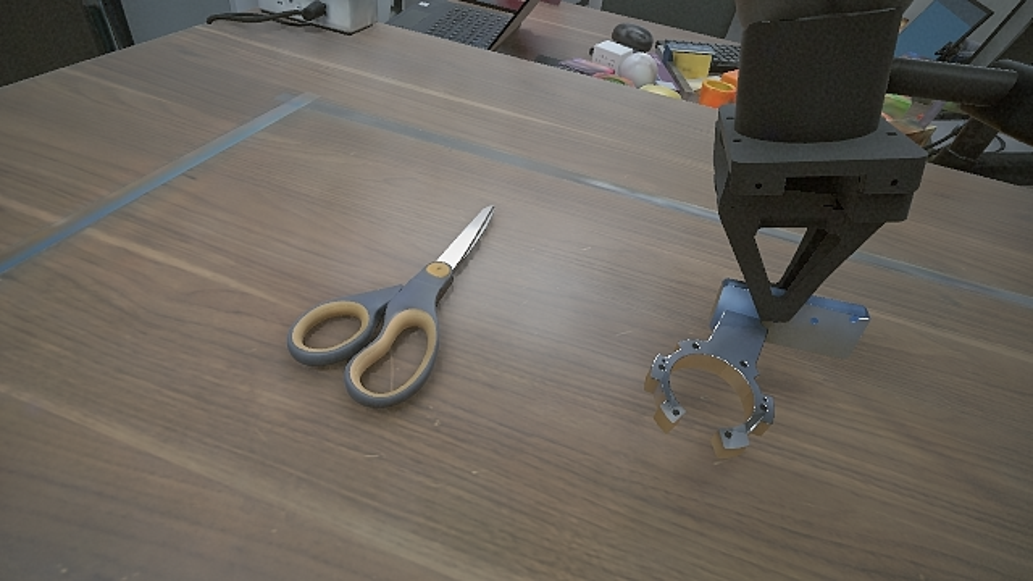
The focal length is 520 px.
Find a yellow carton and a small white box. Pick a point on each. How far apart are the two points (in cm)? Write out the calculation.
Yellow carton: at (698, 60), depth ~ 98.6 cm
Small white box: at (610, 52), depth ~ 90.3 cm
Difference across the image ~ 18.2 cm
Depth difference = 98.6 - 90.3 = 8.3 cm
Distance = sqrt(difference across the image**2 + depth difference**2) = sqrt(18.2**2 + 8.3**2) = 20.0 cm
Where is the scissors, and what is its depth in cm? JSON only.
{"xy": [399, 315], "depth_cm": 30.9}
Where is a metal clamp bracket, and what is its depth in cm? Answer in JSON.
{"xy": [744, 347], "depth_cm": 26.6}
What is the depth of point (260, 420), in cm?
26.1
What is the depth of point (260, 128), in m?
0.472
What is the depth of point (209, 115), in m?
0.476
